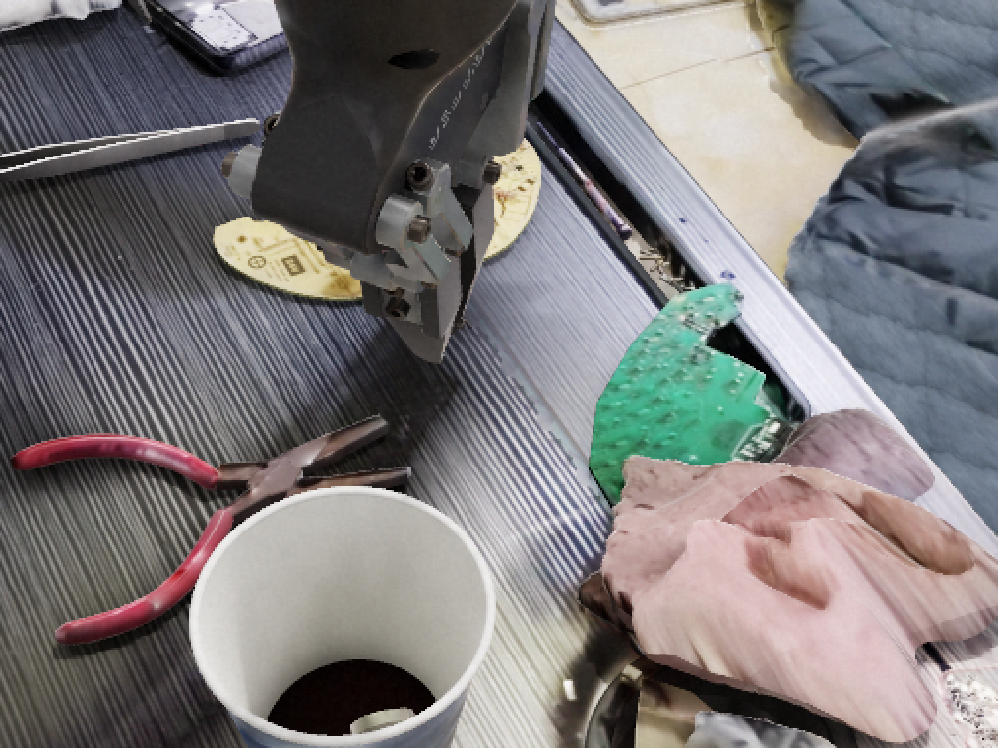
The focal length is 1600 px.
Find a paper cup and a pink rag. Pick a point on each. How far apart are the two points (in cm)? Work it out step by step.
Paper cup: at (363, 585), depth ≈ 47.2 cm
Pink rag: at (678, 573), depth ≈ 49.5 cm
Gap in the image plane ≈ 9.3 cm
Depth gap = 49.5 - 47.2 = 2.3 cm
Total distance = √(gap in the image plane² + depth gap²) = √(9.3² + 2.3²) = 9.6 cm
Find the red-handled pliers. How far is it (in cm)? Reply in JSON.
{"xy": [286, 471], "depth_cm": 54.2}
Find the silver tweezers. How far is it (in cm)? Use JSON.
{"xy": [91, 158], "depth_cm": 62.7}
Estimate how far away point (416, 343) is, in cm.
41.3
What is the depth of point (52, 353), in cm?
57.1
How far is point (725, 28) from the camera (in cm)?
115.9
